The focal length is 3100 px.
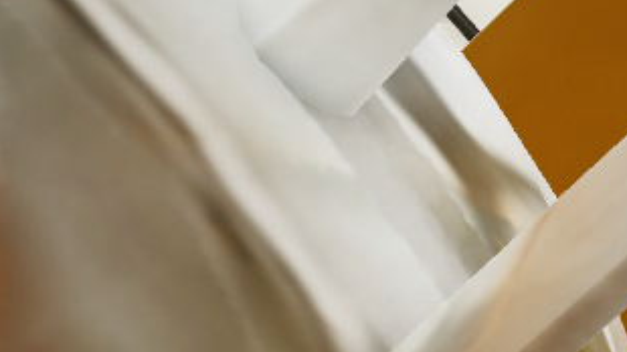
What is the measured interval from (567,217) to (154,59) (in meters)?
0.079

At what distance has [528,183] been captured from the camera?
1.899 feet

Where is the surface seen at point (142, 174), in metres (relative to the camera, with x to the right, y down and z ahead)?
(-0.027, 0.000, 0.486)

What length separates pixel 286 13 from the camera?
0.525 meters

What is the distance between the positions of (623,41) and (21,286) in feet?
1.197

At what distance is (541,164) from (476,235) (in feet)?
0.900

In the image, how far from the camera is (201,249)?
19.08 inches

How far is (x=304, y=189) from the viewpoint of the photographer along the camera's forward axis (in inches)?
20.19

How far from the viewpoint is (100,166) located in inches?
18.99

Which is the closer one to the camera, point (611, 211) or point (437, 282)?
point (611, 211)

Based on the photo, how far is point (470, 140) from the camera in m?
0.570

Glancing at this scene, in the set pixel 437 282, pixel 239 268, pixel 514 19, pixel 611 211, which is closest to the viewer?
pixel 611 211

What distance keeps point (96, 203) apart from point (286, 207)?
0.130 feet

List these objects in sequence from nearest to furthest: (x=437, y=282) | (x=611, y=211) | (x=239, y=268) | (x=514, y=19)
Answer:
1. (x=611, y=211)
2. (x=239, y=268)
3. (x=437, y=282)
4. (x=514, y=19)

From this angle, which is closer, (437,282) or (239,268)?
(239,268)

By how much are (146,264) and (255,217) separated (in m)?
0.027

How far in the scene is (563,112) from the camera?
81.6 cm

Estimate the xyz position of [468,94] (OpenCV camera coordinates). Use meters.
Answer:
(0.029, -0.015, 0.585)

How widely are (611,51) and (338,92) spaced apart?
28.9cm

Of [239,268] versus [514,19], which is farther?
[514,19]

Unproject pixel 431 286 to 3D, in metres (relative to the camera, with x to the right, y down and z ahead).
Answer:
(0.020, 0.019, 0.523)

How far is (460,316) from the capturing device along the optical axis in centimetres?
48.1

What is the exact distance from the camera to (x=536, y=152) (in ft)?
2.689
